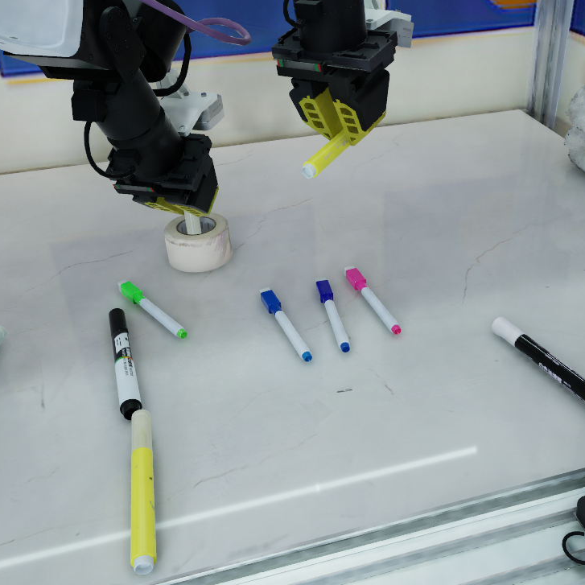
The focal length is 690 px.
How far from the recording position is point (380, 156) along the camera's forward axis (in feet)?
3.23

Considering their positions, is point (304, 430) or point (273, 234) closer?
point (304, 430)

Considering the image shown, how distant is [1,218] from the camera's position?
0.89 m

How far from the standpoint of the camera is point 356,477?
0.50 metres

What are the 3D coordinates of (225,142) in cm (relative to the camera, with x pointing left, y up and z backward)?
(10.2, 23.0, -106.3)

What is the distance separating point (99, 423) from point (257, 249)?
0.29 meters

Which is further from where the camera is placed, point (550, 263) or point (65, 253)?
point (65, 253)

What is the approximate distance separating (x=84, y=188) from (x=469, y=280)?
0.54 meters

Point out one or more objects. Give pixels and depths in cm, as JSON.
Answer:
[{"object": "black pen", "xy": [543, 356], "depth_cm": 57.2}, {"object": "tape roll", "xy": [184, 258], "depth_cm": 74.0}, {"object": "yellow pen", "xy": [146, 500], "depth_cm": 47.8}]

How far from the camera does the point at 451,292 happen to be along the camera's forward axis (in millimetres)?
685

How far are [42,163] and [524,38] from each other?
30.24 inches

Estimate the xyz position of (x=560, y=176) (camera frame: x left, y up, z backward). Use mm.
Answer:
(-357, 154, -894)

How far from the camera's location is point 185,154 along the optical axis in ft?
2.18

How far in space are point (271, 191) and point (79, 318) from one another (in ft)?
1.05

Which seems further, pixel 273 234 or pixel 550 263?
pixel 273 234

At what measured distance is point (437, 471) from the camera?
0.50 metres

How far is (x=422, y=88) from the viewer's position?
3.555 feet

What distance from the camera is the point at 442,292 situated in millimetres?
686
